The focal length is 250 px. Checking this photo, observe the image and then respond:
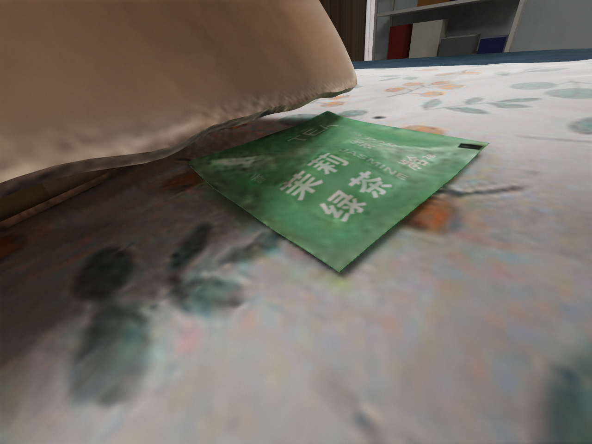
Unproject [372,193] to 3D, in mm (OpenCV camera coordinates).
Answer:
(26, -9, 85)

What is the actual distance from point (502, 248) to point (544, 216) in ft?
0.074

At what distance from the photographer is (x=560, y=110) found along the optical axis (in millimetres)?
145

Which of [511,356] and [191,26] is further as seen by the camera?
[191,26]

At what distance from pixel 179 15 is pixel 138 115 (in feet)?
0.125

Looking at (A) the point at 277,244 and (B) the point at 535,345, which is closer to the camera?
(B) the point at 535,345

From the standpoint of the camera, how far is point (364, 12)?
98.2 centimetres

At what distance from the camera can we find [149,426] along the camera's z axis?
41mm

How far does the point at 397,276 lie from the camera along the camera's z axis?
2.40 inches

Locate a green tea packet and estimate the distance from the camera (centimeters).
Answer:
(342, 175), 9.2 centimeters

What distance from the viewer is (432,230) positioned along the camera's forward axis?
2.88 inches

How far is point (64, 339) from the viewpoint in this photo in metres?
0.056

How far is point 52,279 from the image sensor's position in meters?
0.074

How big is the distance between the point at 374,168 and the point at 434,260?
1.72 inches

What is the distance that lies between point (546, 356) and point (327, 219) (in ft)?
0.173

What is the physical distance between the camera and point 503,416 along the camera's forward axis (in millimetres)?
38

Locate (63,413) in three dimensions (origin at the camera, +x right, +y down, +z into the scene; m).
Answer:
(-0.041, 0.033, 0.044)

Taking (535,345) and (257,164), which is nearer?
(535,345)
